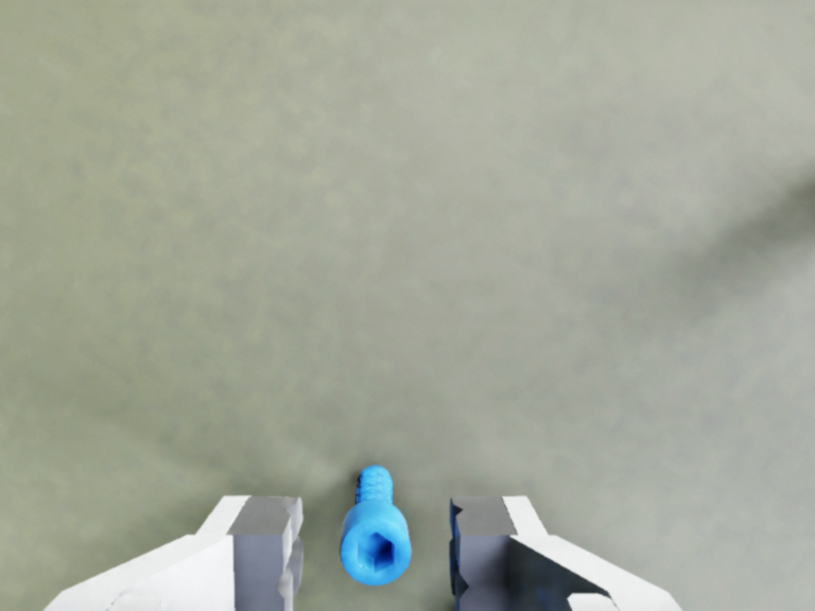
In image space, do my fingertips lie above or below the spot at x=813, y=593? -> Above
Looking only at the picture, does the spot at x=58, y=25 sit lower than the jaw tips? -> Nope
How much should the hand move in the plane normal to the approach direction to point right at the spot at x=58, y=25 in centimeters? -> Left by 7 cm, up by 10 cm
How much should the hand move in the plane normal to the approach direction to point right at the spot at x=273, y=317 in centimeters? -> Left by 2 cm, up by 4 cm
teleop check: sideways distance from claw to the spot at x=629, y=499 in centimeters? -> Right by 6 cm
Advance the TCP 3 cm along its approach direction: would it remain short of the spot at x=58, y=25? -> Nope
